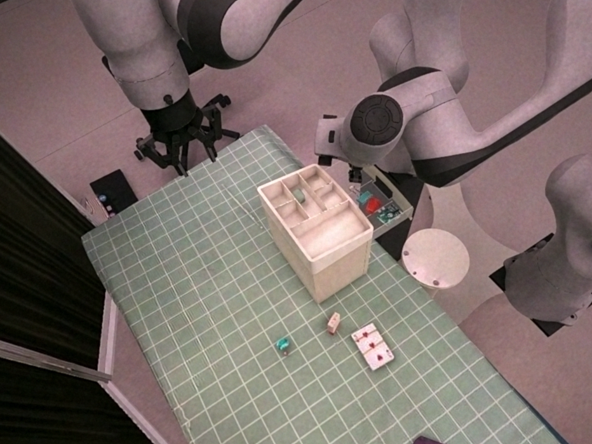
Pixel (316, 295) has a depth from the camera of 34.3 in.
Looking through the camera, the white organizer at pixel (331, 238) is about 31.5 in away.
Seen from the camera, of pixel (184, 161) and pixel (561, 49) the further one is pixel (184, 161).
The estimated depth of pixel (564, 171) from the camera is 24.5 in.
